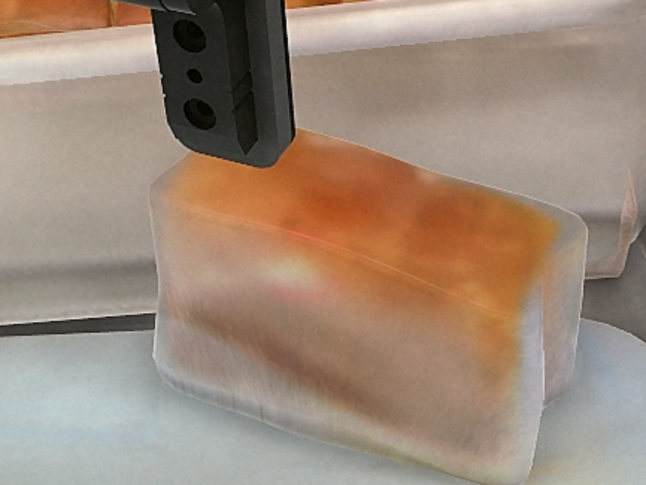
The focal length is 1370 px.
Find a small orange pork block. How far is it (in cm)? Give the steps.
Location: (311, 339)
Edges: (152, 235), (574, 365)
Span in pixels = √((574 - 152)² + (365 - 235)²) = 442 px
Physical span ≈ 10.0 cm
Depth = focal length · physical span / span in pixels = 1370 · 10.0 / 442 = 31.0 cm
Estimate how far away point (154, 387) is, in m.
0.336
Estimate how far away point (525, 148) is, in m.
0.371
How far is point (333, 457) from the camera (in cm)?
31.1
